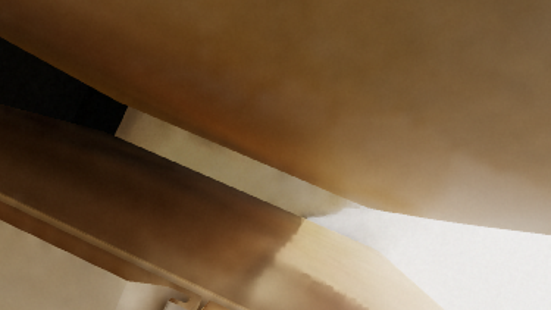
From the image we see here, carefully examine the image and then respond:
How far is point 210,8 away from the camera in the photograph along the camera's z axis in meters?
0.10

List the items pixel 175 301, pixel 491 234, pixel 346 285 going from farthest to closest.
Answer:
pixel 491 234 → pixel 346 285 → pixel 175 301

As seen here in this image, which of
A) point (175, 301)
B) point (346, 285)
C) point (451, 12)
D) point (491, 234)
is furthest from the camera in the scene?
point (491, 234)

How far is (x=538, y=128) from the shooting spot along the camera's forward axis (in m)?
0.09

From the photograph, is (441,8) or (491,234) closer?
(441,8)

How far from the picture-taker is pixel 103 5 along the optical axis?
136mm

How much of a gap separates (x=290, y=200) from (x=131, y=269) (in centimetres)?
56.5

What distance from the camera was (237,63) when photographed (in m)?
0.14

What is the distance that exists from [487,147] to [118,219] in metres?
0.20

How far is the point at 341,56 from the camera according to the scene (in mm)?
93

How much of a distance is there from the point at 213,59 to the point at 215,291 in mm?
111

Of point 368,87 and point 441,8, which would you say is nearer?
point 441,8

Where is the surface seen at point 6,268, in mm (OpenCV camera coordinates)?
(-124, 53, 152)

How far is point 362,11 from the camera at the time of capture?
7.1 centimetres

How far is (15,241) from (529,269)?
0.84 m

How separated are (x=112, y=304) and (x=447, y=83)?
0.16m

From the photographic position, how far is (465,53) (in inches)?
2.74

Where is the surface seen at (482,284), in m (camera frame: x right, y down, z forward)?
(0.419, 0.264, 0.668)

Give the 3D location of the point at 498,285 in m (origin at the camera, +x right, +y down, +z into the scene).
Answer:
(0.450, 0.266, 0.665)

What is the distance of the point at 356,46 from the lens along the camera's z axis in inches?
3.35

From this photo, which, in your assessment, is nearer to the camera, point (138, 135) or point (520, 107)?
point (520, 107)

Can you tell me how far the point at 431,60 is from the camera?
0.08m

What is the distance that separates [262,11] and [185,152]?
0.68 metres
